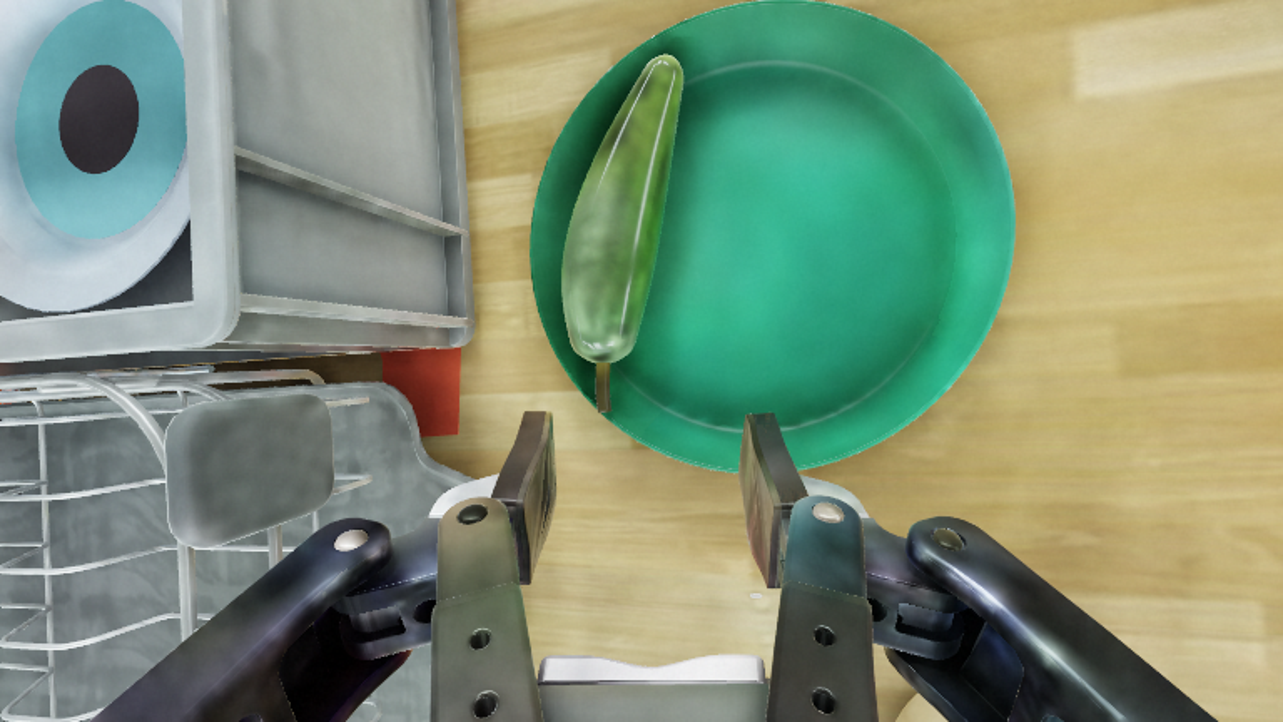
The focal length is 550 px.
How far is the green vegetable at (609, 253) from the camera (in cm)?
22.0
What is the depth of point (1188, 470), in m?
0.198
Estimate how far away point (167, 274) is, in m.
0.310
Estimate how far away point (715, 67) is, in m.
0.234
